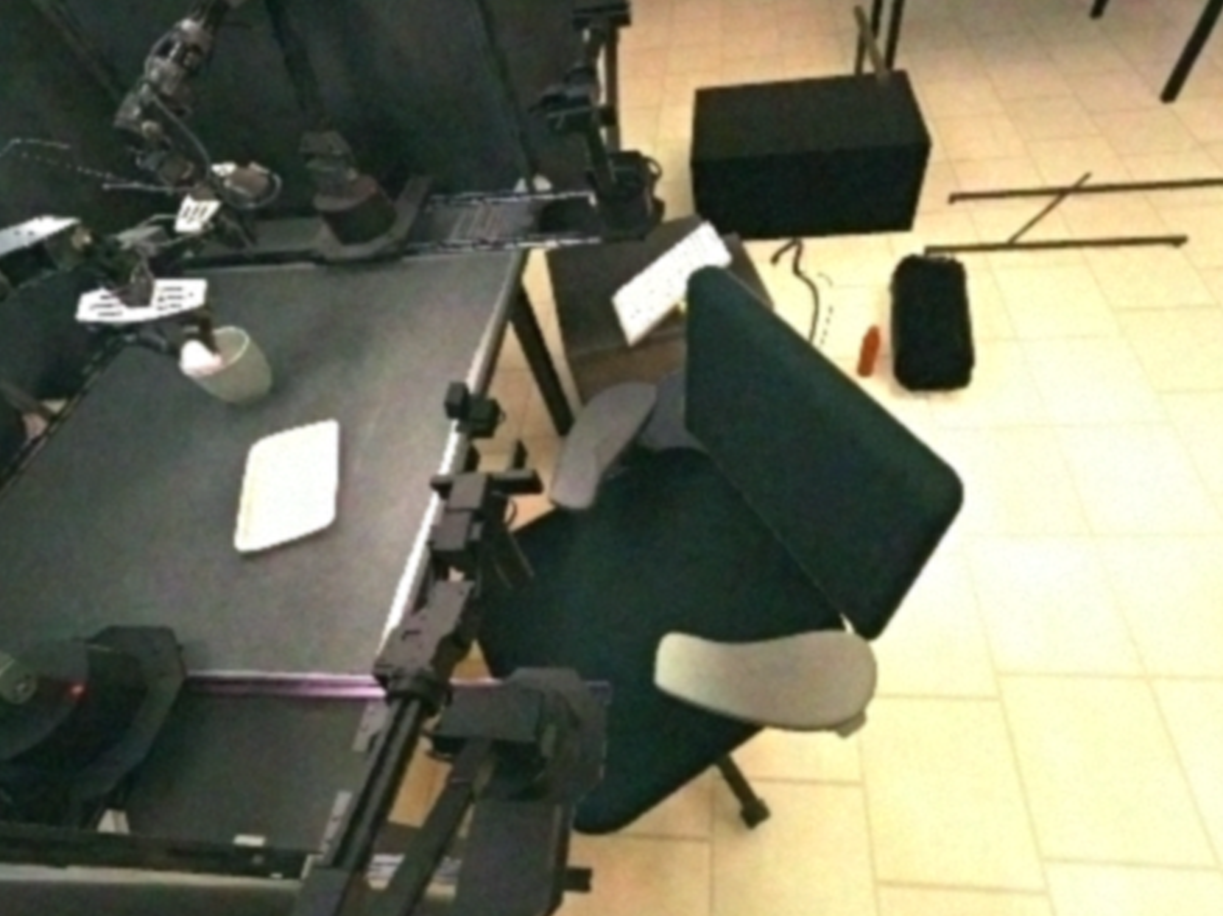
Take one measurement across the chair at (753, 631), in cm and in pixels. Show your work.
True span: about 56.5 cm
Edge pixels: (554, 472), (865, 721)
Span in pixels = sqrt((865 - 554)^2 + (721 - 472)^2) = 398 px
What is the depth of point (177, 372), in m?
1.12
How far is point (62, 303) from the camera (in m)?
1.10
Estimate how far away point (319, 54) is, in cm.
119.8
